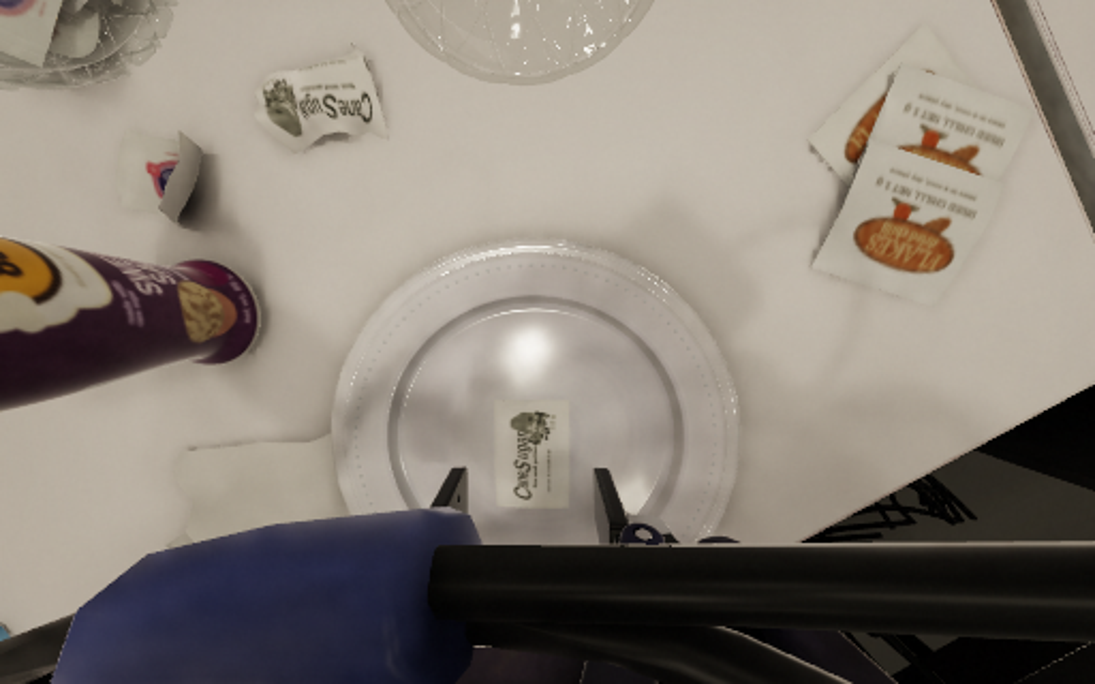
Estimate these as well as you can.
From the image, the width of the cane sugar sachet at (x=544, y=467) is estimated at 4 centimeters.
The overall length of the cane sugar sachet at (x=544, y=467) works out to 6 centimeters.
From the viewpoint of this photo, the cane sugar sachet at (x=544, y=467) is 17 centimeters away.
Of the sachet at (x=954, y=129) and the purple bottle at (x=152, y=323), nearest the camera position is the purple bottle.
